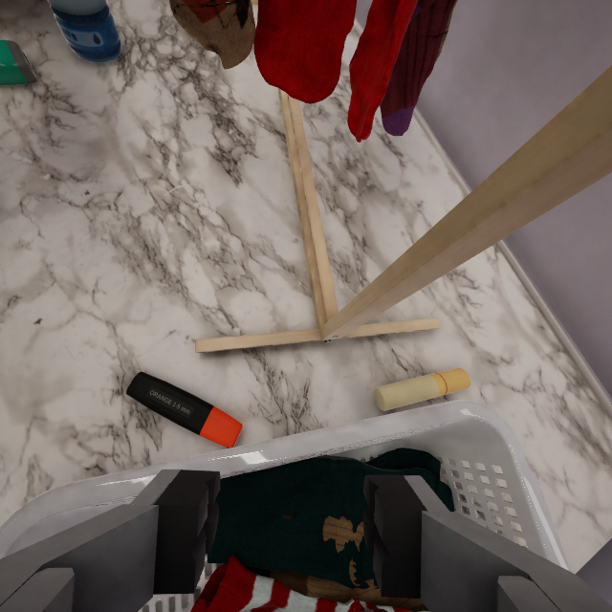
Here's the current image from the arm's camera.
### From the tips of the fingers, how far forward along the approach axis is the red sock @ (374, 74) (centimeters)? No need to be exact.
Around 15 centimeters forward.

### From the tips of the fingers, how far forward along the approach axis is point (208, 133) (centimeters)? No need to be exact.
Around 30 centimeters forward.

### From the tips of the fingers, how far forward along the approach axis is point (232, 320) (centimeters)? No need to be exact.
Around 24 centimeters forward.

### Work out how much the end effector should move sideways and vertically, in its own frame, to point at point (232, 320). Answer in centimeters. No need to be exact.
Move 7 centimeters left and 5 centimeters up.

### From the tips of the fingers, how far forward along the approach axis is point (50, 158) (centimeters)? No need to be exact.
Around 25 centimeters forward.

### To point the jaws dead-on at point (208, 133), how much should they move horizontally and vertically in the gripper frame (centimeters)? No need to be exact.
Shift 12 centimeters left and 30 centimeters up.

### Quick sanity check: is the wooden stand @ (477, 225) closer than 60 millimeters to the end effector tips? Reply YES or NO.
NO

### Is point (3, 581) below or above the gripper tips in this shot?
Point (3, 581) appears below the gripper tips in the shot.

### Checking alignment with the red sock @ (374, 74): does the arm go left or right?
The answer is right.

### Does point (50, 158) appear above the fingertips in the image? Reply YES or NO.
YES.

